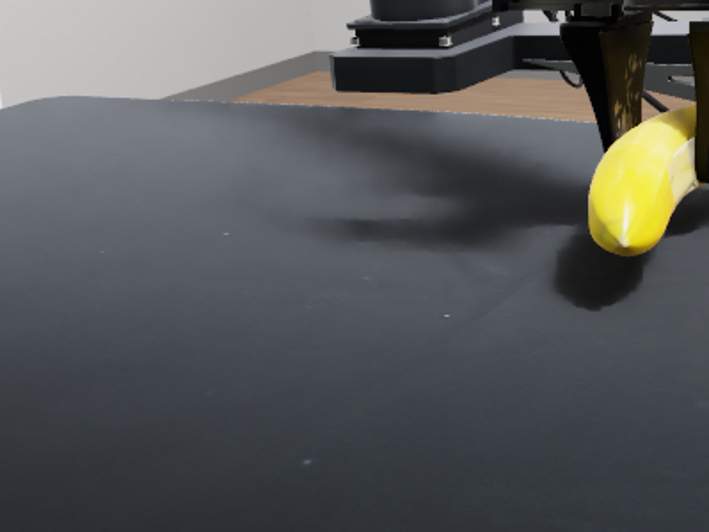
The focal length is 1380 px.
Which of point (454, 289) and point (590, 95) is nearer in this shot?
point (454, 289)

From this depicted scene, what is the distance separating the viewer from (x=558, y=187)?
704 millimetres

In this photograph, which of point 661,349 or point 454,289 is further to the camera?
point 454,289

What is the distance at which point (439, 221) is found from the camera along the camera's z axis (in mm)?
662

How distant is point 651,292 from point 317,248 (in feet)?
0.54

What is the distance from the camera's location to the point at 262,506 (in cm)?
39.8

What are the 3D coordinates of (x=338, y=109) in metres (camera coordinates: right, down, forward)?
(-0.011, -0.107, 0.939)

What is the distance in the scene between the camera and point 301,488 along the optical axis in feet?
1.33

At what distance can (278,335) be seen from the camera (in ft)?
1.74

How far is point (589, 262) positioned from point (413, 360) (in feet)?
0.41

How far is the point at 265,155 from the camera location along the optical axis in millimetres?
824

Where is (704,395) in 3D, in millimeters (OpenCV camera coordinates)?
(113, 42, 448)

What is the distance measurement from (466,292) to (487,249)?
2.24 inches

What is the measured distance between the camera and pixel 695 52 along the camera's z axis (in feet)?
1.87

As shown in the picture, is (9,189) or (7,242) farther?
(9,189)

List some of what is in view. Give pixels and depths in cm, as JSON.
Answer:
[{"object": "yellow banana", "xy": [637, 168], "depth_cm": 53.6}]

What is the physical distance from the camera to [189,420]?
0.46m

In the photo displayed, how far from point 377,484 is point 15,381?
16.7 centimetres
